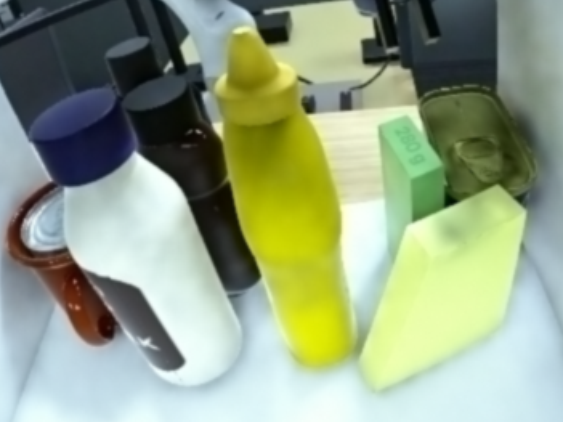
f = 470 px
Question: Ignore everything else; how wide is the yellow mustard bottle at (316, 331)?
Answer: 39 mm

Question: what is distance of the white bottle at (164, 268) to the camera
Answer: 198 mm

Question: Could you check which is nearer to the camera, the pale yellow block or the yellow mustard bottle at (316, 331)?
Answer: The pale yellow block

